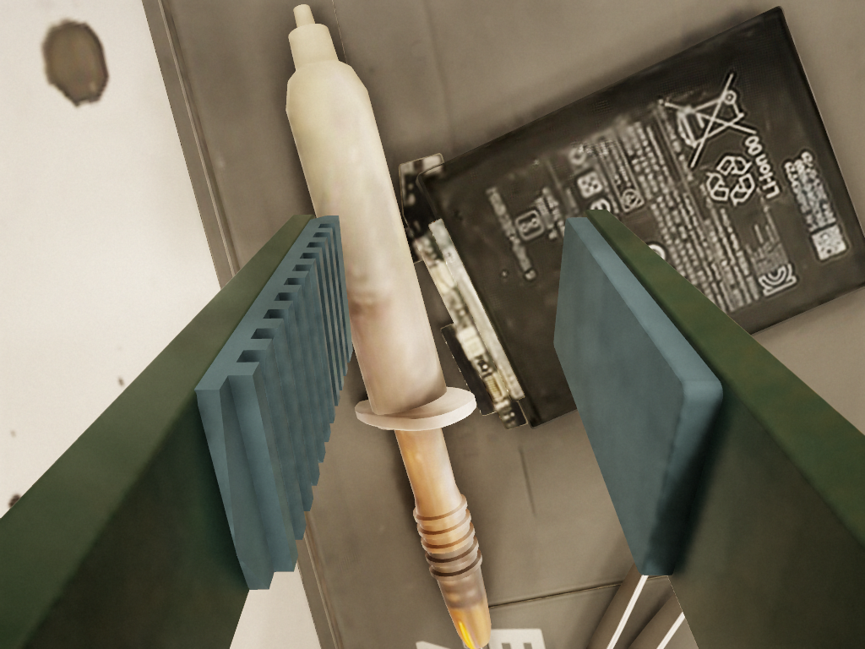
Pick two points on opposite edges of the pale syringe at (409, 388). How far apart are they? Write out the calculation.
Real size ≈ 13.3 cm
Edges: (291, 52), (490, 620)
Size in the image = √((490 - 291)² + (620 - 52)²) = 602 px
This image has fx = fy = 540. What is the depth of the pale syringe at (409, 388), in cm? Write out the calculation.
Distance = focal length · real size / size in the image = 540 · 13.3 / 602 = 11.9 cm
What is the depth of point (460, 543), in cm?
12.2
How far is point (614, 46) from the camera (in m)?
0.120
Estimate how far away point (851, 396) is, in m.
0.130
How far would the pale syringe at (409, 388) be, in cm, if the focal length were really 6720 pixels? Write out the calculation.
Distance = focal length · real size / size in the image = 6720 · 13.3 / 602 = 148.5 cm
